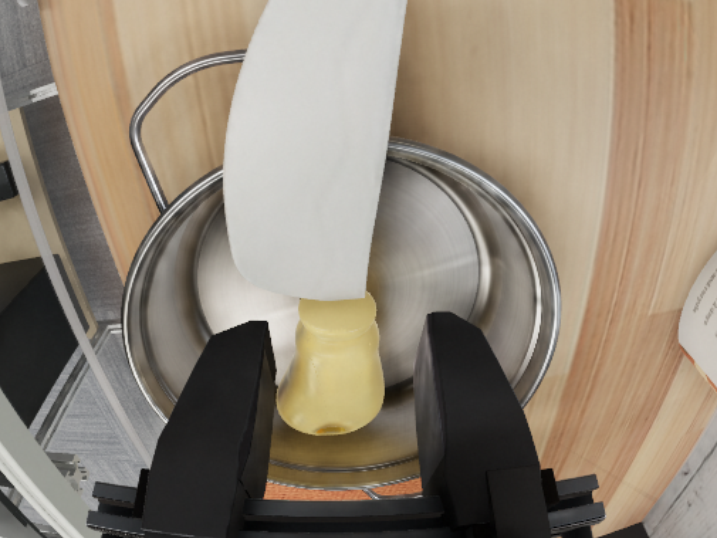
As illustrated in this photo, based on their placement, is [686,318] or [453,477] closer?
[453,477]

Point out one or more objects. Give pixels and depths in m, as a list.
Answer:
- toy knife [298, 131]: 0.064 m

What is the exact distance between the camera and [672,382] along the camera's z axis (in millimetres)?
157

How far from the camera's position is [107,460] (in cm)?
105.3

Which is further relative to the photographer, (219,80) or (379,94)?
(219,80)

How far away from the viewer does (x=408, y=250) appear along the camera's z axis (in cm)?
11.4

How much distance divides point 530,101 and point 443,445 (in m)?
0.080

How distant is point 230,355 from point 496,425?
0.174ft

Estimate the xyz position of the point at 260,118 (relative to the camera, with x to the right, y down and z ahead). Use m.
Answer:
(-0.014, -0.022, 0.062)

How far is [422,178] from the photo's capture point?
10.5 cm

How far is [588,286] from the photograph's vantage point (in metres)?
0.127

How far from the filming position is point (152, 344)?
95mm

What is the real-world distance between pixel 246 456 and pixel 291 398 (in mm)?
41

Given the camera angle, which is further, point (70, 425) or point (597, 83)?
point (70, 425)

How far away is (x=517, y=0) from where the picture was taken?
0.087m

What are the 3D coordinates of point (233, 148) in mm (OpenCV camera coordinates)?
(-19, -18, 64)

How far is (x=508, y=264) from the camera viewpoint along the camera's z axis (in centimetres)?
10.7
